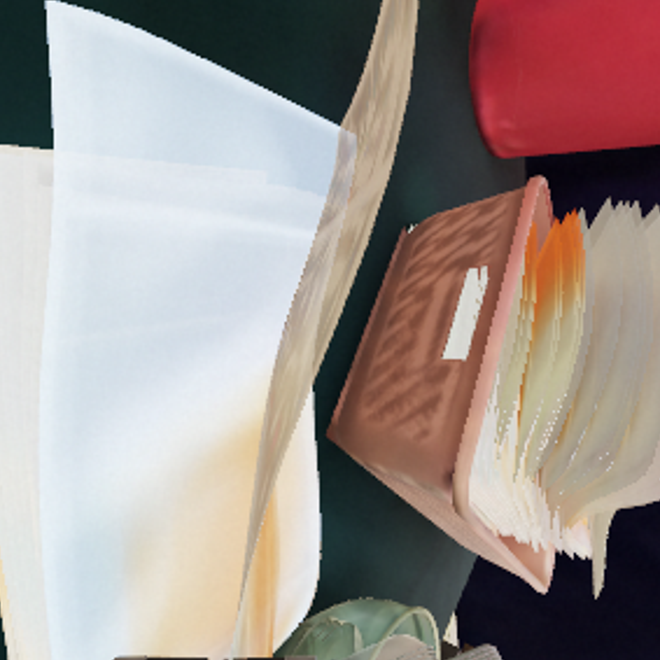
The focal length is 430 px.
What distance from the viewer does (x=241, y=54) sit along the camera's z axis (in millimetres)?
196

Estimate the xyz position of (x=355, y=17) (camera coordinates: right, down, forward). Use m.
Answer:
(0.008, -0.194, 0.273)

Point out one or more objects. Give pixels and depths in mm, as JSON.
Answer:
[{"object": "translucent sheets", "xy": [1, 225], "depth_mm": 72}, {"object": "pink plastic basket", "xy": [420, 423], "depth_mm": 233}]

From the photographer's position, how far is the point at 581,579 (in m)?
0.85

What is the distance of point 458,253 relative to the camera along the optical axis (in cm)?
28.5

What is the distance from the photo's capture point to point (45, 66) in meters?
0.13

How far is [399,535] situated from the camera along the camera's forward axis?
0.38 meters

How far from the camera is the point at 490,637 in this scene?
1.03 meters

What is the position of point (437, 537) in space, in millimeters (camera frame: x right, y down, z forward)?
(93, 204, 451)

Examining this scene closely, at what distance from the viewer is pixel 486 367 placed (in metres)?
0.23

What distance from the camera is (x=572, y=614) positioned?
89.3 centimetres
